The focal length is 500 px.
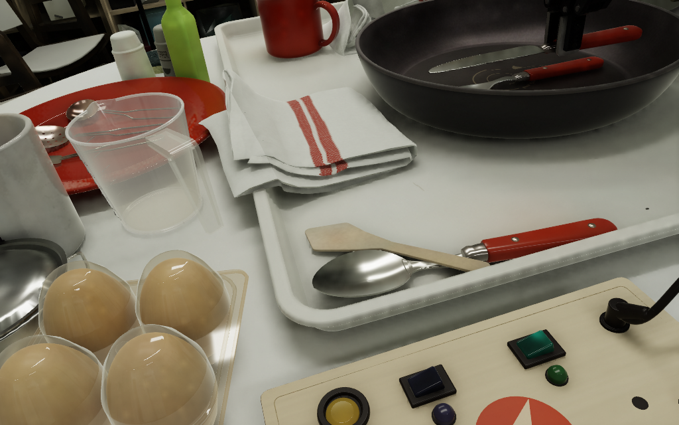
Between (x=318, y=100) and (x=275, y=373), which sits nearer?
(x=275, y=373)

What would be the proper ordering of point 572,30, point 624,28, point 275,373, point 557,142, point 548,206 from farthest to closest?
point 624,28, point 572,30, point 557,142, point 548,206, point 275,373

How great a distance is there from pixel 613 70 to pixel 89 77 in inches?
26.32

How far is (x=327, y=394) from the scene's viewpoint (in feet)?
0.72

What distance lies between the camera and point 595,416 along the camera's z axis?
0.20 meters

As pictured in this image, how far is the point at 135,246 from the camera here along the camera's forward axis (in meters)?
0.37

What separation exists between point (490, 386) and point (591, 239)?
4.80 inches

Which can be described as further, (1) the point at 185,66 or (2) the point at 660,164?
(1) the point at 185,66

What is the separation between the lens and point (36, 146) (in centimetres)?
33.8

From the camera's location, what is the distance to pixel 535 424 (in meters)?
0.20

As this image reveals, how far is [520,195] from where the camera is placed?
0.37m

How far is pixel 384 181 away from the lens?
0.40 metres

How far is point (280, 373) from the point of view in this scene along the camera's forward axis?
10.54 inches

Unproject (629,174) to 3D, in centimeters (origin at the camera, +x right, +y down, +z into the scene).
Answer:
(21.6, -2.8, 37.2)

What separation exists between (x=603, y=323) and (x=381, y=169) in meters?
0.21

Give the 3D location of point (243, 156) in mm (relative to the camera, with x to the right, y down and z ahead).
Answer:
(-72, -42, 377)

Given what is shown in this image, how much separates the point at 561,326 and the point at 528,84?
1.112 ft
